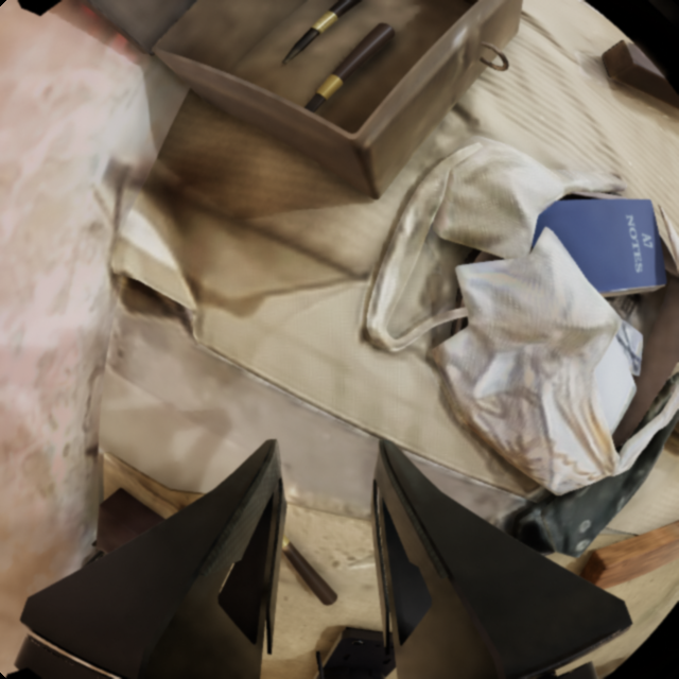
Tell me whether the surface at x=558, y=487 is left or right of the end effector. right
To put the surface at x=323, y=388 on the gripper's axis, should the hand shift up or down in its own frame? down
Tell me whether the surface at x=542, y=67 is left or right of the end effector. right
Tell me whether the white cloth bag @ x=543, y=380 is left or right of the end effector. right
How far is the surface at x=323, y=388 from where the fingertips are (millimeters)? roughly 90 millimeters
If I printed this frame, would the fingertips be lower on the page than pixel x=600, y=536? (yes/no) no
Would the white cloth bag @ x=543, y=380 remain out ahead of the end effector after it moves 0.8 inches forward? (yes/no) yes
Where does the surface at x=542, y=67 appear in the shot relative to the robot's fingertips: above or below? above
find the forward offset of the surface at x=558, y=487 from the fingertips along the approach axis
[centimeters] roughly 3.3 centimeters
